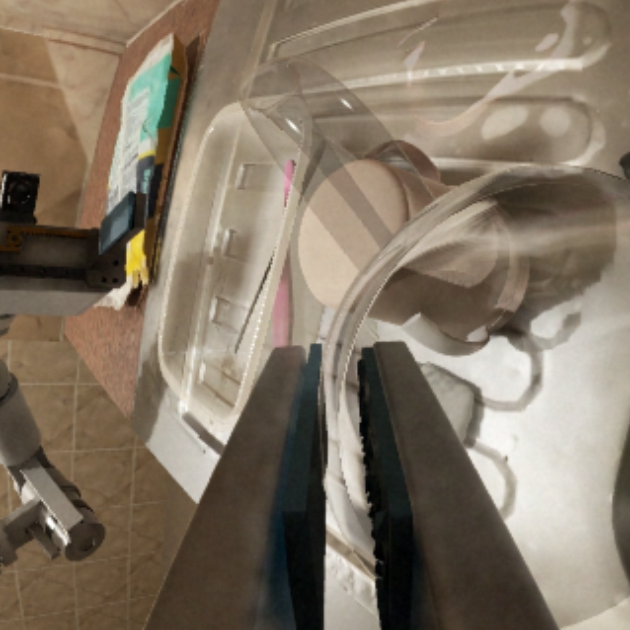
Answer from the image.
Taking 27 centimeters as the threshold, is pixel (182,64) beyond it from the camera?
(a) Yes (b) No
(a) Yes
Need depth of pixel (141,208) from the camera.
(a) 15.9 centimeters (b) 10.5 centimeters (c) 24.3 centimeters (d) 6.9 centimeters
(c) 24.3 centimeters
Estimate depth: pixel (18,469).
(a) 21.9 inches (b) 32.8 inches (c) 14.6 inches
(a) 21.9 inches
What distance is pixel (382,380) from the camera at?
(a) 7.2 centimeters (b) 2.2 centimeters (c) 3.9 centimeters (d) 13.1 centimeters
(a) 7.2 centimeters
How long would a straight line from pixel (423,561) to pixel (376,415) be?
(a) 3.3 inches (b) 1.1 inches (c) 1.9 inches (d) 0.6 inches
(b) 1.1 inches
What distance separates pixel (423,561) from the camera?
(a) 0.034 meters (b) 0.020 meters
(a) 0.034 meters
